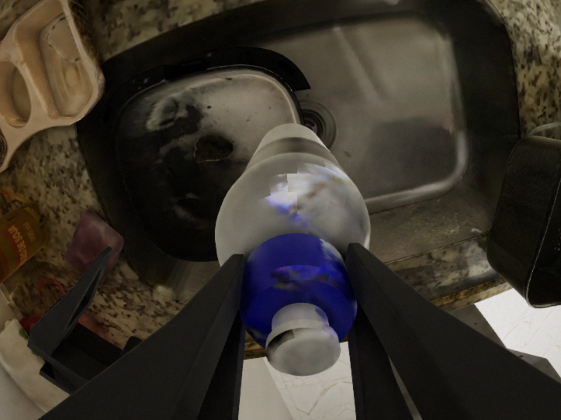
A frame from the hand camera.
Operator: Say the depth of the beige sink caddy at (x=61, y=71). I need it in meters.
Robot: 0.266 meters.
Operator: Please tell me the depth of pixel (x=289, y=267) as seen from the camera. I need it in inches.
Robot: 2.5 inches.
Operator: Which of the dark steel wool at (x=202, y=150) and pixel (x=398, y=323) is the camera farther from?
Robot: The dark steel wool at (x=202, y=150).
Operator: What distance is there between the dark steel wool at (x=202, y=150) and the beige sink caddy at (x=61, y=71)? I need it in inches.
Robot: 9.0 inches.
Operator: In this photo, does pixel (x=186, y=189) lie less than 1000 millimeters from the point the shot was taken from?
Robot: Yes.
